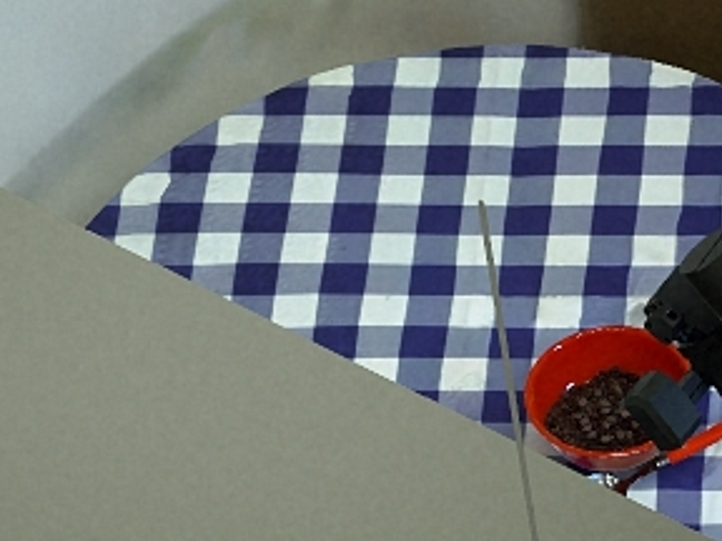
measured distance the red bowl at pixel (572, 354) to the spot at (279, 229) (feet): 1.2
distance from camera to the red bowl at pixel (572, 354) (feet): 16.2
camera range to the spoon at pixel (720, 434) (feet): 16.0
